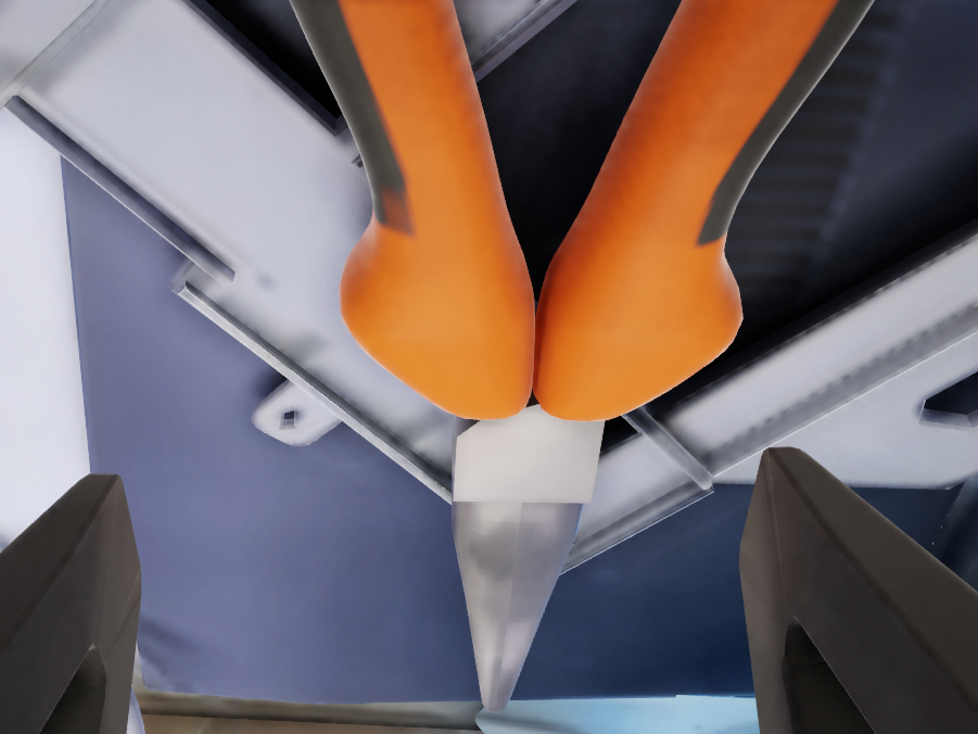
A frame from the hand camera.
Q1. What's the remaining forward stroke to the orange needle nose pliers? Use centimeters.
A1. About 2.7 centimetres

Q2. The point at x=521, y=334 or the point at x=21, y=178 — which is the hand nearer to?
A2. The point at x=521, y=334

Q3. Are you pointing at the orange needle nose pliers closely enough that the miss is under 2 centimetres? Answer yes or no.
A3. No

